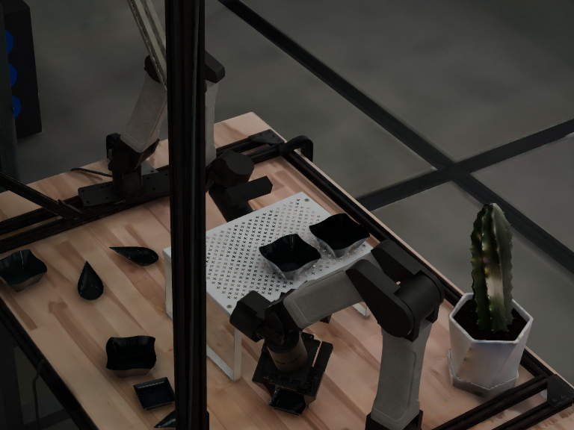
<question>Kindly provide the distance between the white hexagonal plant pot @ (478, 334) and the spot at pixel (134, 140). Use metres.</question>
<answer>0.80</answer>
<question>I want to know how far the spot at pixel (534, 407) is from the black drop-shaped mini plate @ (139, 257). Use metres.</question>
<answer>0.83</answer>
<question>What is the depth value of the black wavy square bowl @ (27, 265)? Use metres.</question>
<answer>2.55</answer>
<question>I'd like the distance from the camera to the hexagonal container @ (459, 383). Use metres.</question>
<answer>2.31</answer>
